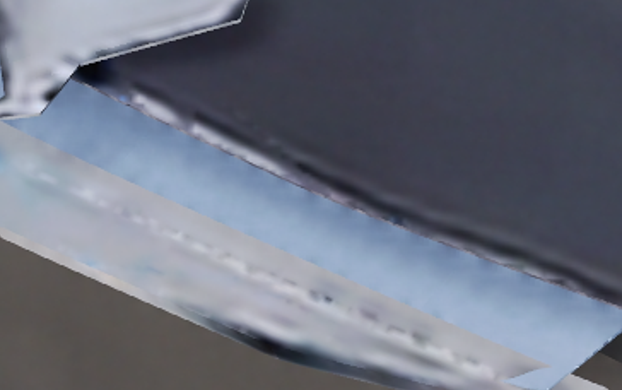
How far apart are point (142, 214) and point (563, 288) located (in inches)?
2.82

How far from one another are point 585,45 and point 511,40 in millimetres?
12

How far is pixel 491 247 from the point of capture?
45.8 centimetres

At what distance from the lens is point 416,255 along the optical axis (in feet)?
1.56

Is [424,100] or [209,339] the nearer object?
[424,100]

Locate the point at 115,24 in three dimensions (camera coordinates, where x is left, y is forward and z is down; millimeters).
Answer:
(32, 473, -28)

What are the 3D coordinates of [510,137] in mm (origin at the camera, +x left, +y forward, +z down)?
(-32, 470, -9)

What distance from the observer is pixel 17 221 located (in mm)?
476

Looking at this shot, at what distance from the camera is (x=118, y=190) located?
18.84 inches

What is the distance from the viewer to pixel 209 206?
0.48m

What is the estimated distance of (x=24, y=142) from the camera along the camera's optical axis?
48.3 cm

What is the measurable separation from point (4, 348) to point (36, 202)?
0.476 ft

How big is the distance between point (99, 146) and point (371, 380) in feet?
0.21

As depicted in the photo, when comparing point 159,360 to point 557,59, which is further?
point 159,360

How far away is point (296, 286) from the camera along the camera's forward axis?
46.9 cm

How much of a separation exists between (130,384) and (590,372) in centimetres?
14.2

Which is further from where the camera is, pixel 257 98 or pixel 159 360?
pixel 159 360

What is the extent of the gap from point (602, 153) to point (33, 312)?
166 mm

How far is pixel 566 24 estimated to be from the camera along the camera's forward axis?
483mm

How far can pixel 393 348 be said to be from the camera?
0.46 m

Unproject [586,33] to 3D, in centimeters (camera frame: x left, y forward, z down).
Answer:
(-4.6, 48.2, -2.7)
